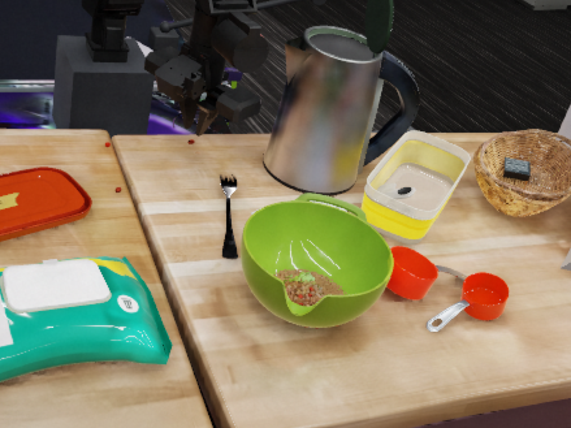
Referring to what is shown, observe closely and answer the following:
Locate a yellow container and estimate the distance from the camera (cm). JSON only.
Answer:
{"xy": [406, 221], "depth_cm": 116.0}

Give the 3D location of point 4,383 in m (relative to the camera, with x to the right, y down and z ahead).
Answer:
(-0.280, 0.169, 0.842)

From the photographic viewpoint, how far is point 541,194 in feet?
4.043

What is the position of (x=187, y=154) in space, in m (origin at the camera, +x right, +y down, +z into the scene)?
(-0.148, -0.091, 1.266)

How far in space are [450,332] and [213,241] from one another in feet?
1.093

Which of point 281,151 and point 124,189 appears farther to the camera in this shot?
point 281,151

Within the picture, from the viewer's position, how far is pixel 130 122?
1507 millimetres

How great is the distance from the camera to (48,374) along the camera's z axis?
2.829 feet

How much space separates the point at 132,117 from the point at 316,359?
71.5 cm

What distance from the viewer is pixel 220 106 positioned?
46.67 inches

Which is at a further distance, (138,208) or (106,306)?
(138,208)

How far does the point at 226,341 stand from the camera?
0.953 metres

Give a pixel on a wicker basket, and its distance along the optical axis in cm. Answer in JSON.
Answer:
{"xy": [509, 207], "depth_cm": 127.0}

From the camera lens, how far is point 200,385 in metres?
0.936

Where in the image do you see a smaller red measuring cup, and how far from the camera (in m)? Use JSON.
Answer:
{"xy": [492, 301], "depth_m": 1.100}

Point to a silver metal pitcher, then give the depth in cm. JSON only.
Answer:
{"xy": [346, 72], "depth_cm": 114.5}

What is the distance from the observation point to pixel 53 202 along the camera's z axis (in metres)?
1.076

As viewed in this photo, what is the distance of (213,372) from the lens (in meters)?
0.909

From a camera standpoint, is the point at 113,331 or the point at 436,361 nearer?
the point at 113,331

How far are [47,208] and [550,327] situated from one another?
2.242 feet

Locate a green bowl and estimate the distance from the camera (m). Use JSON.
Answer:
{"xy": [303, 242], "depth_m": 1.082}

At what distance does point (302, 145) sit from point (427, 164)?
26.1 cm
